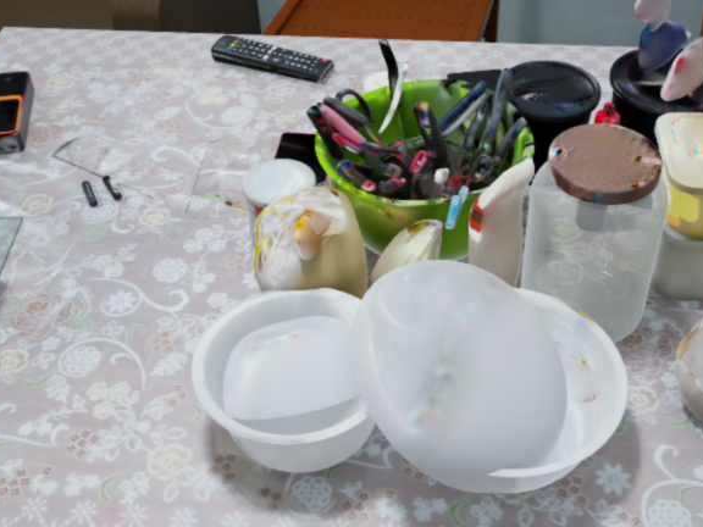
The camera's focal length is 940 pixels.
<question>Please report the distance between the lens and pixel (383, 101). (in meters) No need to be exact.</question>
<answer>Maybe 1.08 m.</answer>
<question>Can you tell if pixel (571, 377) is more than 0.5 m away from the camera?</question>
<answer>yes</answer>
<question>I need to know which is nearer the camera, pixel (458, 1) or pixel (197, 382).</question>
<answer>Pixel (197, 382), by the look of it.</answer>
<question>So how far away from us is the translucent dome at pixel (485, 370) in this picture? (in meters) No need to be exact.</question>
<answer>The translucent dome at pixel (485, 370) sits about 0.76 m away.</answer>
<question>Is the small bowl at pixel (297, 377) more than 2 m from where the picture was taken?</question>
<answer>no</answer>
